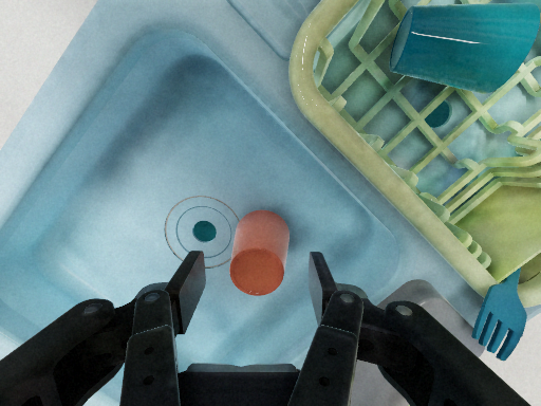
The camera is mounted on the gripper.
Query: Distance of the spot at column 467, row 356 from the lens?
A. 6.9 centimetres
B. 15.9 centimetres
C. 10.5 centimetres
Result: A
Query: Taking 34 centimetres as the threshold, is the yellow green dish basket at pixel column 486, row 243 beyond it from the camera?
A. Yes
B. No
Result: B
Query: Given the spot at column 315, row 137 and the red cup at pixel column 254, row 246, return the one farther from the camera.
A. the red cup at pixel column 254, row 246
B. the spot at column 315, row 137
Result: A
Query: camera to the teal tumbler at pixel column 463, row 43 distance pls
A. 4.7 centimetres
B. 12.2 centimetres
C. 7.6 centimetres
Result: B
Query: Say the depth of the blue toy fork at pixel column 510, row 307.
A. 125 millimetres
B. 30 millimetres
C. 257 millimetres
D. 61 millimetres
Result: A
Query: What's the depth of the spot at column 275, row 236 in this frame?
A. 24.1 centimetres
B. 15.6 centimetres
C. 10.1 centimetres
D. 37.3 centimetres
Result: B
